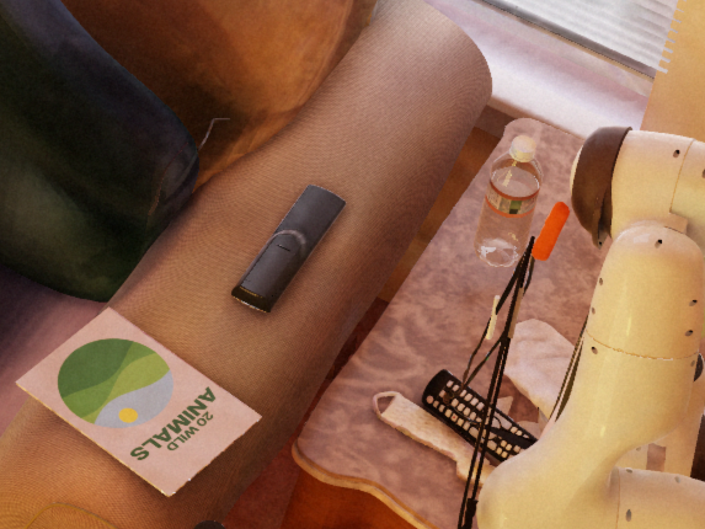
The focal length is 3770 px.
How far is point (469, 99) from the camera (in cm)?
464.8
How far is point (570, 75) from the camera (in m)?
4.894
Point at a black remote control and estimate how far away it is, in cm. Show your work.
Position in the image: (305, 222)
Edge pixels: (271, 236), (306, 260)
Apparent size = sqrt((306 - 271)^2 + (260 - 236)^2) = 42 px
Real size ≈ 4.9 cm
Depth = focal length * real size / apparent size = 3770 * 4.9 / 42 = 439.8 cm
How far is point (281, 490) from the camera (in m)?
5.038
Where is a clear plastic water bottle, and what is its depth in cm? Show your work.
Position in the image: (498, 229)
Edge pixels: (482, 204), (533, 216)
Apparent size = sqrt((533 - 482)^2 + (216 - 204)^2) = 52 px
Real size ≈ 6.3 cm
Depth = focal length * real size / apparent size = 3770 * 6.3 / 52 = 456.8 cm
